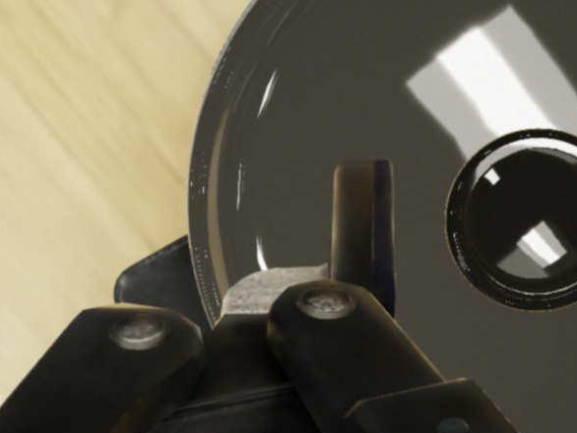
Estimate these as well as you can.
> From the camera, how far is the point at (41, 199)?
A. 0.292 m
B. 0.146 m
A
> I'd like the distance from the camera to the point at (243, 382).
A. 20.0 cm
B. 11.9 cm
B
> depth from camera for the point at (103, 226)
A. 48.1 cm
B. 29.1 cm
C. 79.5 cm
B
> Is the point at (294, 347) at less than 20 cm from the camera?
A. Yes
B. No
A
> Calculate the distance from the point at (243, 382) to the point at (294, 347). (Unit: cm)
0.7 cm
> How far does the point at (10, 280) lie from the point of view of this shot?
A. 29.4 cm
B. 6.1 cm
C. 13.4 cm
A
